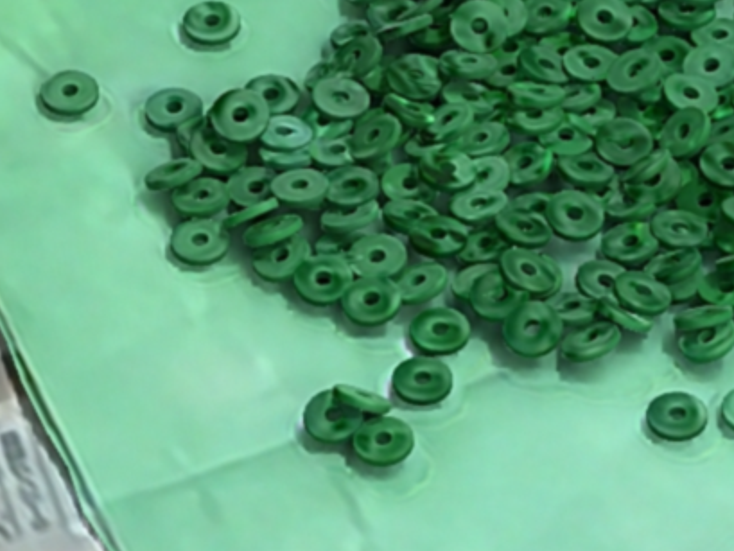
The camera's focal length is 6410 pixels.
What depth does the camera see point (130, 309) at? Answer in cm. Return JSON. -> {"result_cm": 107.5}
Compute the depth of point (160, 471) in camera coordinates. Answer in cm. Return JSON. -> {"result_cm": 104.9}
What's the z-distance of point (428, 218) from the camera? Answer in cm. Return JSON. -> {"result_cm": 108.2}
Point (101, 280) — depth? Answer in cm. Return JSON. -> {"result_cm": 107.9}
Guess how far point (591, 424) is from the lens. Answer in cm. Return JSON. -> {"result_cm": 105.5}
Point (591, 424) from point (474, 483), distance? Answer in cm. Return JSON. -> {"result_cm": 2.3}
